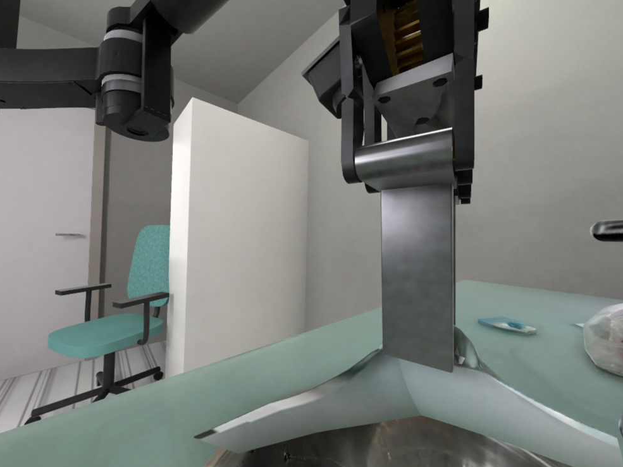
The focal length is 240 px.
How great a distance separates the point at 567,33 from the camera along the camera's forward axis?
82.3cm

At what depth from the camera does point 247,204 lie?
1.502m

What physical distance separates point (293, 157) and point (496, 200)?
1253 millimetres

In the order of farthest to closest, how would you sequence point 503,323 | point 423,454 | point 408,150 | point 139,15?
point 503,323
point 139,15
point 423,454
point 408,150

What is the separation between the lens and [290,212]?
172.9 cm

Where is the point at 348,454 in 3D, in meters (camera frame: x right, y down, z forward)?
(0.038, 0.229, 0.250)

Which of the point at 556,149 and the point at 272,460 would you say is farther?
the point at 556,149

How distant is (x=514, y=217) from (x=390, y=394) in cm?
110.7

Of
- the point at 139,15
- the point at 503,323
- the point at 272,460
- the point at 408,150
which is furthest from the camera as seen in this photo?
the point at 503,323

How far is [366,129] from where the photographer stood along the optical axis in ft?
0.301

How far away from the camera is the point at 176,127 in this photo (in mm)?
1532

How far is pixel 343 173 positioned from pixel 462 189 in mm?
57

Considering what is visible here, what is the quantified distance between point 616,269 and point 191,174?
1.738 m

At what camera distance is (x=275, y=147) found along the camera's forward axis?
64.51 inches

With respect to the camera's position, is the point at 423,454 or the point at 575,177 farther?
the point at 575,177

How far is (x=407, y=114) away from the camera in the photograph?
94mm

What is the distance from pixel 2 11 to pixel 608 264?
1.480 meters

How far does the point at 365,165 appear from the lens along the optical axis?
71mm

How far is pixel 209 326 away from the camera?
1.349 metres

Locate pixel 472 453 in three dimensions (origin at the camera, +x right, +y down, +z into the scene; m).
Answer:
(0.147, 0.202, 0.221)

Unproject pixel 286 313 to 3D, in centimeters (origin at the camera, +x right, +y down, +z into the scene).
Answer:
(-18.6, 56.7, 170.7)

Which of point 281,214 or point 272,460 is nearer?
point 272,460

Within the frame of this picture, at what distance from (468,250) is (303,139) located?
1.335 metres
